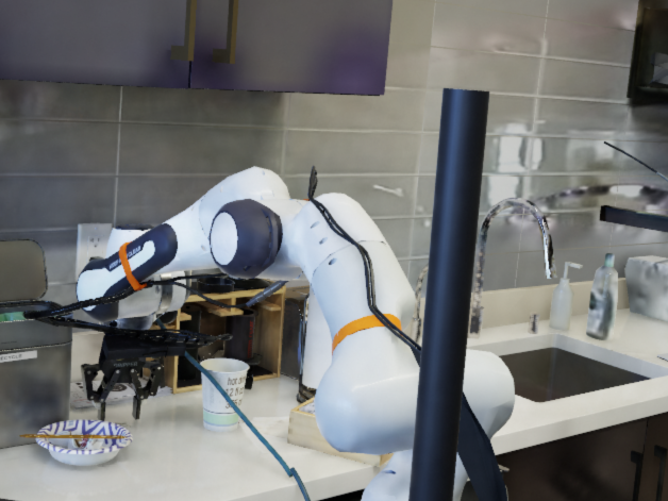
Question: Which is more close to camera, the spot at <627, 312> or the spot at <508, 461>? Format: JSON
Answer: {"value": "spot at <508, 461>"}

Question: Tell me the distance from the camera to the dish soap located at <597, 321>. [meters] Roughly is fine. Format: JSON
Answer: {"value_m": 2.8}

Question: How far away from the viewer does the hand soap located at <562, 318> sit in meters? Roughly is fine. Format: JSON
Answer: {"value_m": 2.9}

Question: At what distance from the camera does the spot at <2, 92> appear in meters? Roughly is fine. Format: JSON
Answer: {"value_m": 1.9}

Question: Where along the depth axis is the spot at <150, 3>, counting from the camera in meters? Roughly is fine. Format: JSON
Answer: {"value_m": 1.7}

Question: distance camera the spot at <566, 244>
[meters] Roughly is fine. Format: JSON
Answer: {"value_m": 3.0}

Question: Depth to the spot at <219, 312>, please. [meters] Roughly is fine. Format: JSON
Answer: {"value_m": 2.1}

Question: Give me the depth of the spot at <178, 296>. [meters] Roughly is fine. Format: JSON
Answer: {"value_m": 1.7}

